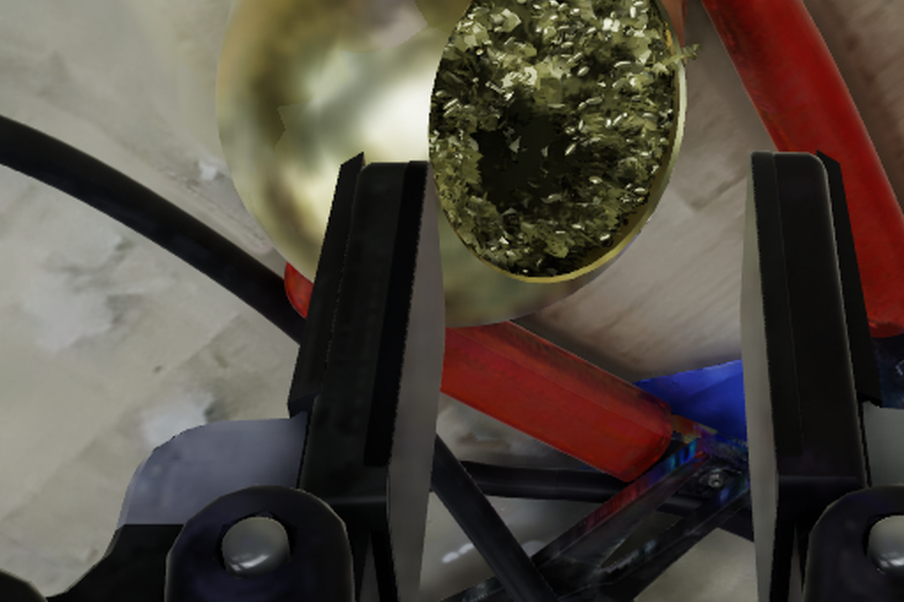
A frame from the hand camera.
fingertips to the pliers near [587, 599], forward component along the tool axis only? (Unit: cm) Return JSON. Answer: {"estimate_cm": 10.3}
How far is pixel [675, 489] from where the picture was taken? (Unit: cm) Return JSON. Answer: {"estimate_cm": 34.3}
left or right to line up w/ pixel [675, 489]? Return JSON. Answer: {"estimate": "right"}
